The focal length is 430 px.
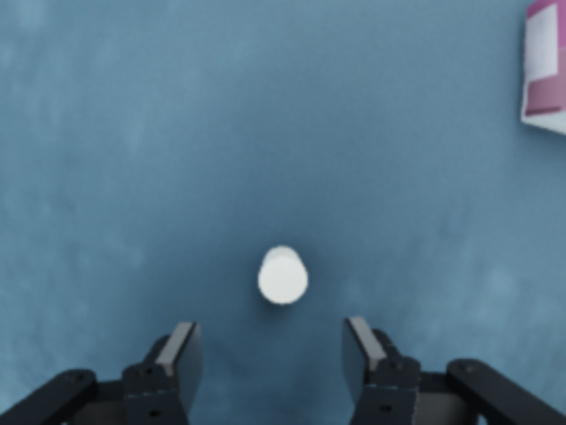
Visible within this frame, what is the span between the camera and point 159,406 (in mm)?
80

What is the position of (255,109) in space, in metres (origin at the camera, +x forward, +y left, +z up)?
(0.189, 0.012, 0.046)

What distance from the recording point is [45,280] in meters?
0.198

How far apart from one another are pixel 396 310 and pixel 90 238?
0.155 m

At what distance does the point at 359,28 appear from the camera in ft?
0.606

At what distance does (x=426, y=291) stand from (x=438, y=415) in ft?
0.357

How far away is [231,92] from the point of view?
0.188 m

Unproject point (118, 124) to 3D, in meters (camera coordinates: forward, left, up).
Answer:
(0.188, 0.077, 0.042)

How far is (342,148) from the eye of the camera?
0.192m

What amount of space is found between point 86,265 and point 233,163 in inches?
3.56

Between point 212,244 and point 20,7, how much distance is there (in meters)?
0.163

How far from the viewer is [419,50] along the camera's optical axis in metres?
0.187

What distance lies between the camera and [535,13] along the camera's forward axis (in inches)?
6.78

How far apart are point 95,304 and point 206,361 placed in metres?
0.064

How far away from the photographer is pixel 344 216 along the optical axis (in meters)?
0.197

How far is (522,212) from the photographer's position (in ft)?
0.651

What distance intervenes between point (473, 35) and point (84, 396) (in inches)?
8.60

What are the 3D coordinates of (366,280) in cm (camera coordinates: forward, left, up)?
(20.1, -4.0, -3.3)
